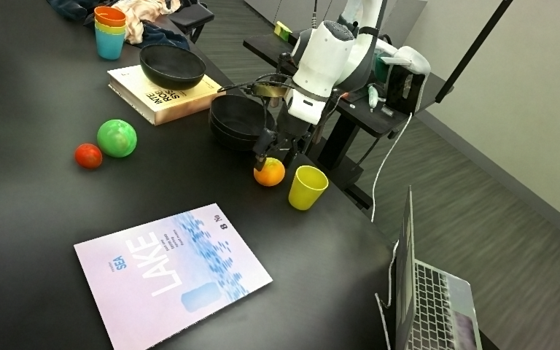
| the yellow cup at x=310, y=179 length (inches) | 4.1 |
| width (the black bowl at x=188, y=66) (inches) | 6.1 |
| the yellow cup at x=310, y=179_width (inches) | 2.8 |
